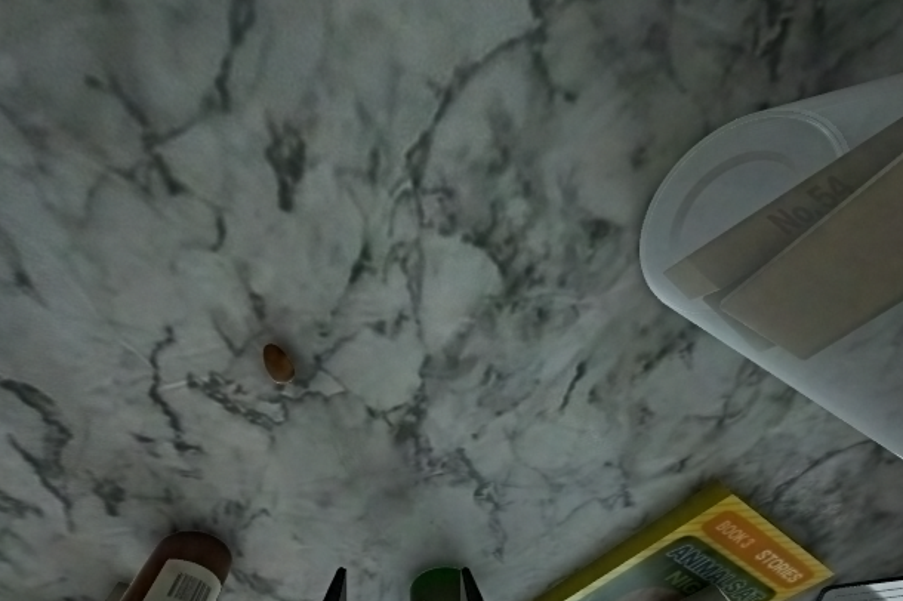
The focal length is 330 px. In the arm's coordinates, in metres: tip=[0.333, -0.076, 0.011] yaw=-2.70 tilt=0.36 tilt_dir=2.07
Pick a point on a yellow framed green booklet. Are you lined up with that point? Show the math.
Yellow framed green booklet: at (600, 592)
Going straight down, the gripper lands at: (401, 427)
Gap right in the picture ≈ 0.136 m
Gap up in the picture ≈ -0.137 m
Picture right, in the arm's axes = (cos(yaw), sin(yaw)) = (cos(-2.70), sin(-2.70)) = (-0.904, -0.427)
Picture up, in the arm's axes = (-sin(yaw), cos(yaw)) = (0.427, -0.904)
Move = gap right × picture right + gap up × picture up = 0.136 × (-0.904, -0.427) + (-0.137) × (0.427, -0.904) = (-0.181, 0.066) m
Target = tip + move = (0.333, -0.076) + (-0.181, 0.066) = (0.152, -0.010) m
Distance to move = √((-0.181)² + 0.066²) = 0.193 m
Lined up (within 0.02 m)? 0.193 ≥ 0.02, so no
